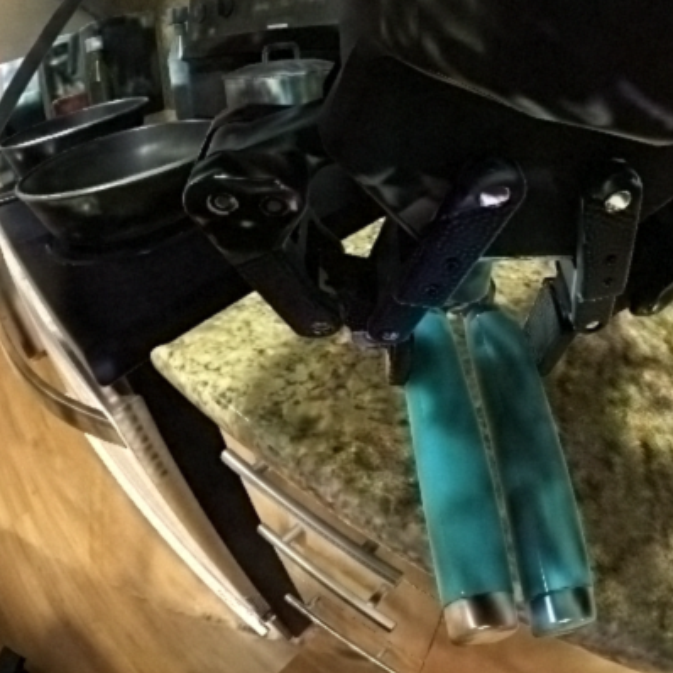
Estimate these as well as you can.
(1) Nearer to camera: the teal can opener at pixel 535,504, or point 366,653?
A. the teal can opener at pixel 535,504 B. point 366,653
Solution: A. the teal can opener at pixel 535,504
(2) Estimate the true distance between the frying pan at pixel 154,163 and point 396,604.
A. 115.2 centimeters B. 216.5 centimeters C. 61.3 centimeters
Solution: C. 61.3 centimeters
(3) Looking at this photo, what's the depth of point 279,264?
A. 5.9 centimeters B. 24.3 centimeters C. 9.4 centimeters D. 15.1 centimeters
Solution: C. 9.4 centimeters
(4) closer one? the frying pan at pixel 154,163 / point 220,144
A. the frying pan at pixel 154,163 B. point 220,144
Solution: B. point 220,144
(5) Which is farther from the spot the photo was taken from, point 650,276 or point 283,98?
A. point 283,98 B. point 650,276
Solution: A. point 283,98
